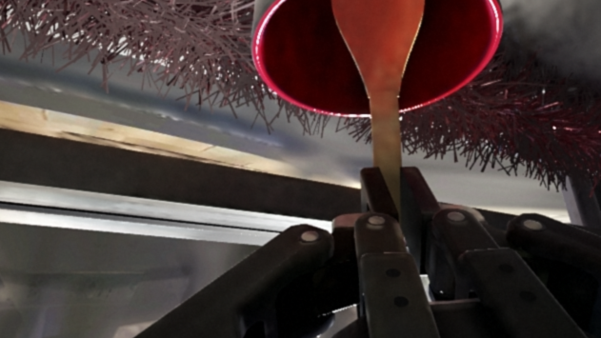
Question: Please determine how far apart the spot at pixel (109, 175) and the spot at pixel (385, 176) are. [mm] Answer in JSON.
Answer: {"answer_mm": 314}

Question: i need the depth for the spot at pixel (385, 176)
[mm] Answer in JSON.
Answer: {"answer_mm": 168}

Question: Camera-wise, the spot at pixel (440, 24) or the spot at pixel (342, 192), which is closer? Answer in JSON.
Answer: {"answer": "spot at pixel (440, 24)"}

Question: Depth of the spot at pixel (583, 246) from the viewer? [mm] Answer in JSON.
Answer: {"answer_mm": 110}

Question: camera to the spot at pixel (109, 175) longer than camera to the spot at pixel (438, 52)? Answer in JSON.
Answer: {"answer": true}

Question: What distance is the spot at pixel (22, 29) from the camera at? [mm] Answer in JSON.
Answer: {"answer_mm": 222}

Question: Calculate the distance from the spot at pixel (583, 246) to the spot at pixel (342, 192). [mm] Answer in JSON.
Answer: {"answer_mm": 412}

